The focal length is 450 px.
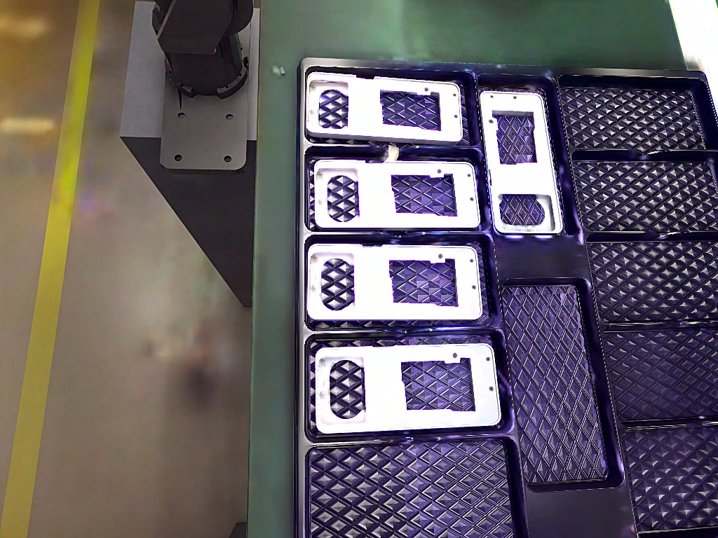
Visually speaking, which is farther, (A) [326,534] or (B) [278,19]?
(B) [278,19]

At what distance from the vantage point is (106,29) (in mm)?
1292

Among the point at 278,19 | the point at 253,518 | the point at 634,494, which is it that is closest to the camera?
the point at 253,518

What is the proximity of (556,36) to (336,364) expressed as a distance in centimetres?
39.1

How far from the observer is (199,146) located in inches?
15.04

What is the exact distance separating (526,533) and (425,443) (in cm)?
8.8

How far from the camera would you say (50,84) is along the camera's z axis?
1229 millimetres

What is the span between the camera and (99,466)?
1.001 m

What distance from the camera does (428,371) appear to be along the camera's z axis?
352mm

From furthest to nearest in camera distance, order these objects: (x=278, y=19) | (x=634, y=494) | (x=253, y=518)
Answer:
(x=278, y=19) > (x=634, y=494) > (x=253, y=518)

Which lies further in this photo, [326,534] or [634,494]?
[634,494]

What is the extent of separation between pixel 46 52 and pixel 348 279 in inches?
53.99

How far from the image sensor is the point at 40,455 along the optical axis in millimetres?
994

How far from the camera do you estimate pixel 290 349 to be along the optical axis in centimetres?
34.7

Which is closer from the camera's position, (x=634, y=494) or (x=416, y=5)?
(x=634, y=494)

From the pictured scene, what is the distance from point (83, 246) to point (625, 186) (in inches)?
45.83

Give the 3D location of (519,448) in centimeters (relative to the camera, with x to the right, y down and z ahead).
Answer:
(11.6, 13.0, 32.8)

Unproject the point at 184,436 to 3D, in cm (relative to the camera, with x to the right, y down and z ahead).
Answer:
(-39.8, 38.1, 103.6)

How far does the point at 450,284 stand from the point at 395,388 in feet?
0.319

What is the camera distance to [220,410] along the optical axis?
105.8cm

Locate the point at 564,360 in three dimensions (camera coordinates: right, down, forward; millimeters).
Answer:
(165, 74, 366)

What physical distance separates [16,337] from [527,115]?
1.178m

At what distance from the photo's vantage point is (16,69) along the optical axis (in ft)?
4.034
